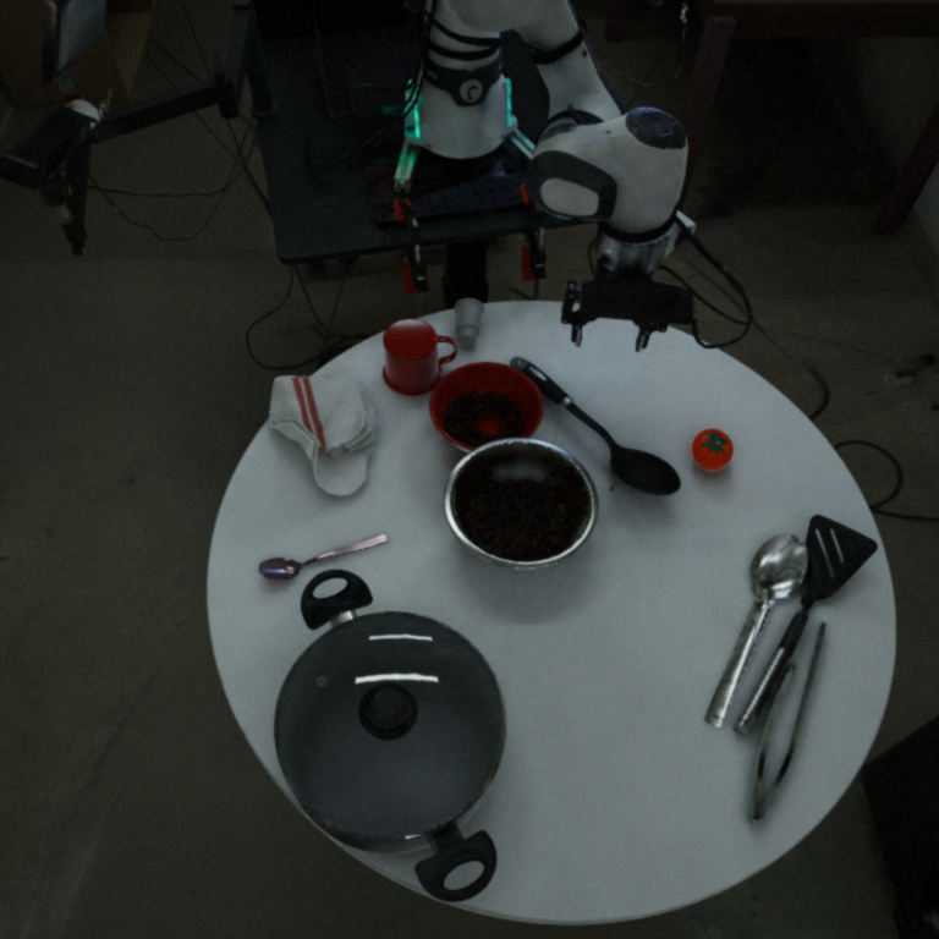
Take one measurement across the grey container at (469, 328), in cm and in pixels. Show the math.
Real size ≈ 7.7 cm
Opposite edges: (469, 298), (469, 346)
Size in pixels = 346 − 298 = 48 px
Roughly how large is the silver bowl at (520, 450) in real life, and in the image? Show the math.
Real size ≈ 19.9 cm
Opposite edges: (444, 503), (598, 503)
Size in pixels = 598 − 444 = 154 px
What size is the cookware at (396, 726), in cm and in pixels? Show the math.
Real size ≈ 24.2 cm
Opposite edges: (273, 726), (505, 726)
Size in pixels = 505 − 273 = 232 px
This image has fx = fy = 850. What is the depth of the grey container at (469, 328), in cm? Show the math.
Distance = focal length × real size ÷ size in pixels = 850 × 7.7 ÷ 48 = 136.4 cm
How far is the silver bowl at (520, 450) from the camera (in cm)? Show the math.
Distance = focal length × real size ÷ size in pixels = 850 × 19.9 ÷ 154 = 109.8 cm
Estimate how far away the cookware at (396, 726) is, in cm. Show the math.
Distance = focal length × real size ÷ size in pixels = 850 × 24.2 ÷ 232 = 88.7 cm
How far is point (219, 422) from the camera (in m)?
2.156
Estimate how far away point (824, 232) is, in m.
2.599
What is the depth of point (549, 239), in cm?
256.1
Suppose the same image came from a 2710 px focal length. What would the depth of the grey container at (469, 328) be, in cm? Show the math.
Distance = focal length × real size ÷ size in pixels = 2710 × 7.7 ÷ 48 = 434.7 cm
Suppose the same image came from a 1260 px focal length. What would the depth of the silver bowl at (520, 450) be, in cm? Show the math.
Distance = focal length × real size ÷ size in pixels = 1260 × 19.9 ÷ 154 = 162.8 cm
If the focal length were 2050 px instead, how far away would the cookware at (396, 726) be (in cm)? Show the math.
Distance = focal length × real size ÷ size in pixels = 2050 × 24.2 ÷ 232 = 213.8 cm
